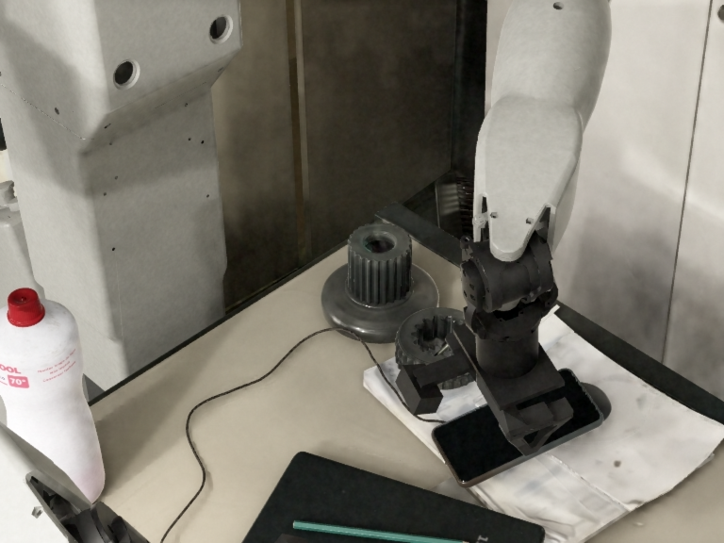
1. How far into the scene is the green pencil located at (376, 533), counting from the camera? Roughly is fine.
About 1.3 metres.
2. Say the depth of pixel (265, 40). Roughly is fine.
About 2.3 metres.
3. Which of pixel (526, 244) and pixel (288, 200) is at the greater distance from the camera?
Pixel (288, 200).
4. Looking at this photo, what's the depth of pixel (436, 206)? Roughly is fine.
About 2.9 metres.
